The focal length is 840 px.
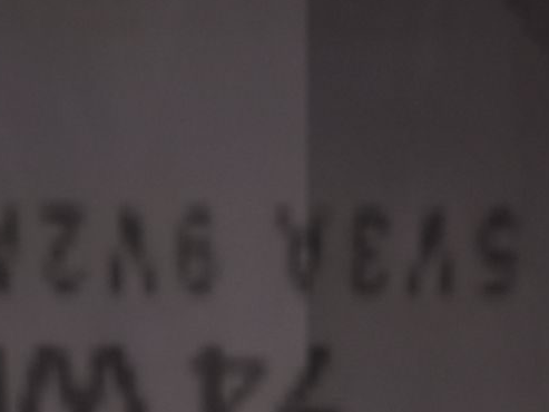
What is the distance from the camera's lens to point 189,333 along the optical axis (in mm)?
63

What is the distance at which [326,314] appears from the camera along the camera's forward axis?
0.062 metres

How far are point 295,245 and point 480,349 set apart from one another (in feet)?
0.053

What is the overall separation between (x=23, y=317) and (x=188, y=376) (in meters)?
0.013

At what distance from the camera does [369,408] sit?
64mm

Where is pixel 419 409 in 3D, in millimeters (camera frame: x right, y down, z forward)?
(11, 16, 64)

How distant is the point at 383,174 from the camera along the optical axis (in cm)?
6.0

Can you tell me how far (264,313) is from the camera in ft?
0.204

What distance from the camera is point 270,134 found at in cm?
5.9

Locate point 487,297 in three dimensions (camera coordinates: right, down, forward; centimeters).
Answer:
(1.6, 0.7, 6.2)

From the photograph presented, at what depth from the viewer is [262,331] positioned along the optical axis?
0.062 metres

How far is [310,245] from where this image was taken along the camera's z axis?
0.061 metres

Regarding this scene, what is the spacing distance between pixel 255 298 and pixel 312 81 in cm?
1.6

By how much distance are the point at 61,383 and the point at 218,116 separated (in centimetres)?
2.3

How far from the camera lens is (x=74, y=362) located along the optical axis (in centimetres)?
6.3

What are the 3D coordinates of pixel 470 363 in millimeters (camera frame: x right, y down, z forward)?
(15, 12, 63)

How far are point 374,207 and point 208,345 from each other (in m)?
0.016
